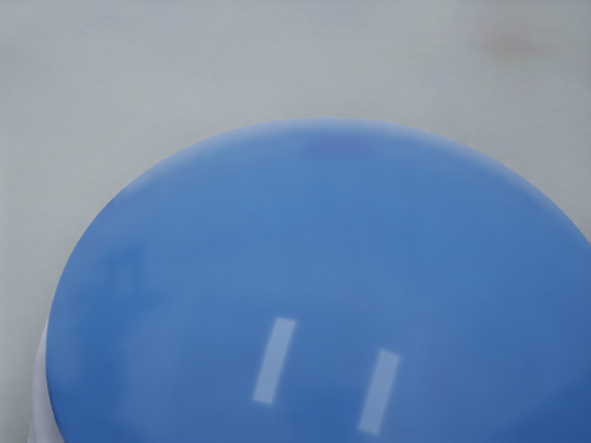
Prompt: Judging from the image, how far is point (305, 218) from point (253, 400)?
Options: 23 mm | 101 mm | 11 mm | 48 mm
Response: 23 mm

Prompt: Judging from the image, how far is point (16, 405) from point (21, 159)?
Options: 111 mm | 62 mm
Response: 62 mm

Prompt: Judging from the image, how far is point (249, 248) from point (127, 376)?
Options: 42 mm | 19 mm
Response: 19 mm

Prompt: How far away does point (127, 376) sit from the point where this was shot?
Options: 47 mm | 110 mm | 72 mm | 169 mm
Response: 72 mm

Prompt: Which object has the greater depth, point (16, 405) or point (249, 248)?
Options: point (249, 248) | point (16, 405)
Response: point (16, 405)

